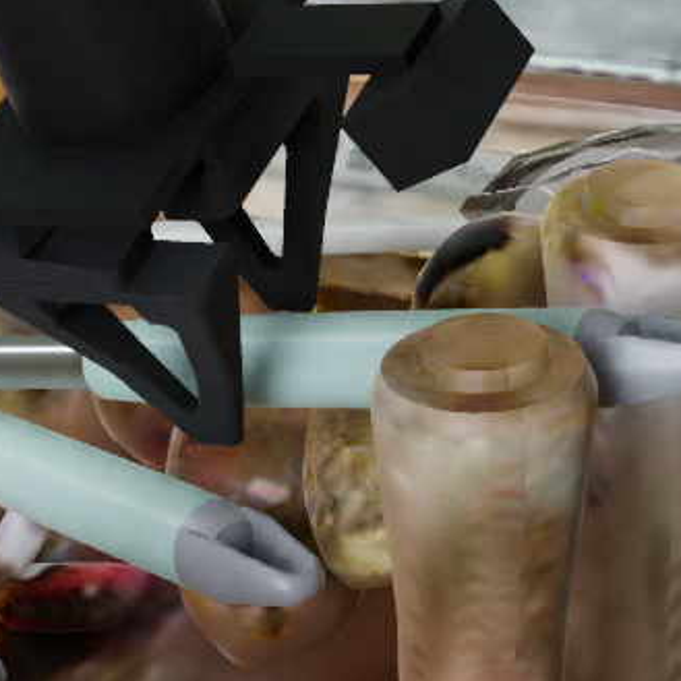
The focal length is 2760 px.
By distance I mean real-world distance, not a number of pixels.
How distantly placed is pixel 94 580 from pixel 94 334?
0.702ft

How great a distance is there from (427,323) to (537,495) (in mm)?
74

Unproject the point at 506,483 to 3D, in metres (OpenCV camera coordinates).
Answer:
(0.039, 0.033, 0.646)

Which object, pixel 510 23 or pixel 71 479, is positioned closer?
pixel 510 23

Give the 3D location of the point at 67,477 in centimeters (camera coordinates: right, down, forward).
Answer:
(-7.5, 3.7, 75.5)

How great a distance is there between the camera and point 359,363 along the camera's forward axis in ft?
2.344

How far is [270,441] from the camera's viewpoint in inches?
30.30

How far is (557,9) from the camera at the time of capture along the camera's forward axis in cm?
108.6

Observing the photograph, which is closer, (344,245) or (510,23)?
(510,23)

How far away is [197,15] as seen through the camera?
0.668m

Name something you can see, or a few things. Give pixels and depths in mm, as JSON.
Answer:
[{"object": "light brown cylinder", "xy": [495, 491], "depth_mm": 647}, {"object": "green handled toilet brush", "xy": [5, 466], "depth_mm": 774}]

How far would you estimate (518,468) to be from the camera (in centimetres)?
64.5

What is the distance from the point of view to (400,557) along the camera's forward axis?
0.672 m

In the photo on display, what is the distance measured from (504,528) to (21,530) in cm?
29.6

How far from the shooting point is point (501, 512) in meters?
0.650

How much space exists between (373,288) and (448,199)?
0.139ft

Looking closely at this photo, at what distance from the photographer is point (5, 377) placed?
79.0 cm
